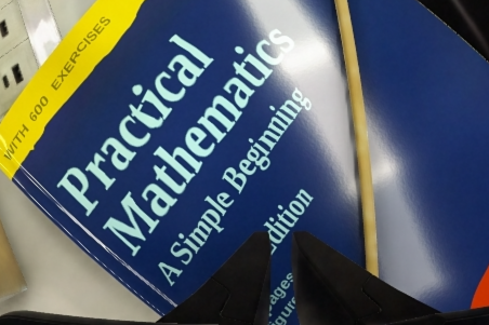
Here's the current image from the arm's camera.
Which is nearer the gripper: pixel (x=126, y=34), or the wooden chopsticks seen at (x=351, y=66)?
The wooden chopsticks seen at (x=351, y=66)
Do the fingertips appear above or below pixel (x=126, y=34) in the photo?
Below
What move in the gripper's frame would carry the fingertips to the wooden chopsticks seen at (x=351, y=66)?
3.2cm right, then 4.9cm up, then 5.7cm forward
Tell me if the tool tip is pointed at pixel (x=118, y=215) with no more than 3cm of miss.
No
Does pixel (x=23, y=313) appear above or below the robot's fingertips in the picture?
Below
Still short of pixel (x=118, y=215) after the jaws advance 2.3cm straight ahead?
Yes
